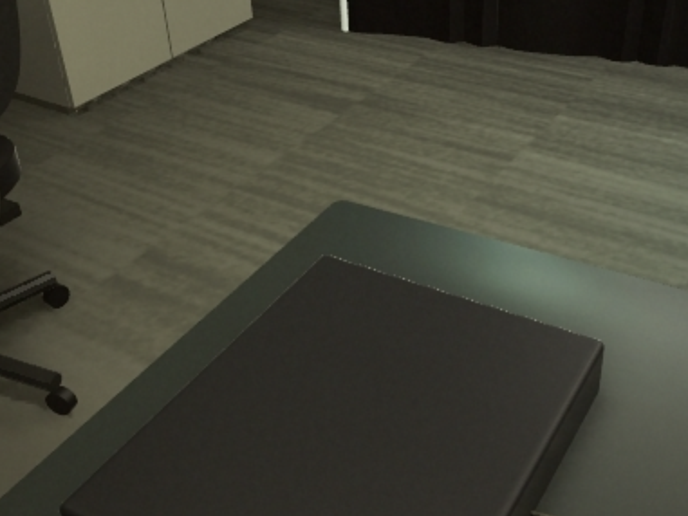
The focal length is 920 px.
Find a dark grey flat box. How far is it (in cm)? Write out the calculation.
Pixel: (351, 397)
Edges: (148, 420), (583, 420)
Size in the image = 583 − 148 = 435 px
Physical size ≈ 32.2 cm
Depth = focal length × physical size ÷ size in the image = 920 × 32.2 ÷ 435 = 68.1 cm
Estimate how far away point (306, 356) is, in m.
0.73
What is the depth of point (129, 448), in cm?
65.4
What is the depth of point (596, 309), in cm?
85.3
